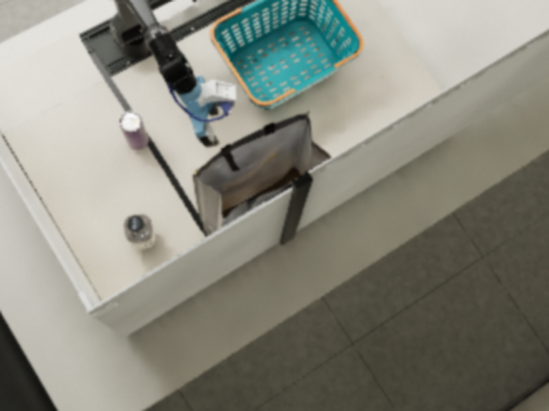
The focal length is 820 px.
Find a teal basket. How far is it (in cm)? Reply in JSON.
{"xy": [335, 60], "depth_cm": 231.8}
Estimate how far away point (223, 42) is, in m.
2.194
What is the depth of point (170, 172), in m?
2.182
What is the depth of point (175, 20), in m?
2.412
